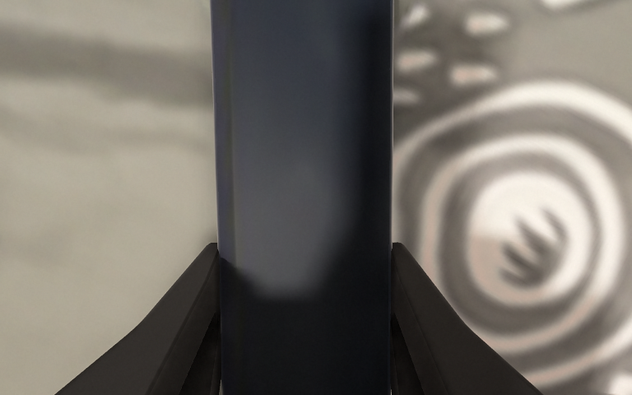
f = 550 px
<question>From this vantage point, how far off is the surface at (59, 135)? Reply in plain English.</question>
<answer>Around 13.1 centimeters.</answer>
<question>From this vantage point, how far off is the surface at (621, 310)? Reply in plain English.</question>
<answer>Around 13.4 centimeters.</answer>
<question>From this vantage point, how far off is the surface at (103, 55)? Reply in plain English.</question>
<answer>Around 12.9 centimeters.</answer>
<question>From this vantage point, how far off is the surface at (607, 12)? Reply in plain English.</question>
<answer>Around 12.7 centimeters.</answer>
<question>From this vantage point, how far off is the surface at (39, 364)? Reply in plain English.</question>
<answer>Around 14.5 centimeters.</answer>
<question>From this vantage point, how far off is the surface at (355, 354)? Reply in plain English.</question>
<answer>Around 11.2 centimeters.</answer>
